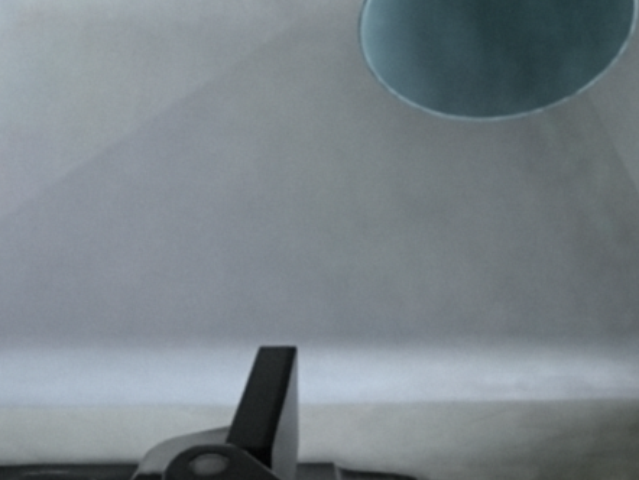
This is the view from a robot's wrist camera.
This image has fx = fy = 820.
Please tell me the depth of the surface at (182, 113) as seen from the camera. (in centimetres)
36
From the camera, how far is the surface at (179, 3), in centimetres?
38
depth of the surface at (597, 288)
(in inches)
14
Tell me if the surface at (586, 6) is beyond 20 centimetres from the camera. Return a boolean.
True
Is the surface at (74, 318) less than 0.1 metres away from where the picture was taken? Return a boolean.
False
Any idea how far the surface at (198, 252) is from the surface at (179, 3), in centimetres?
12
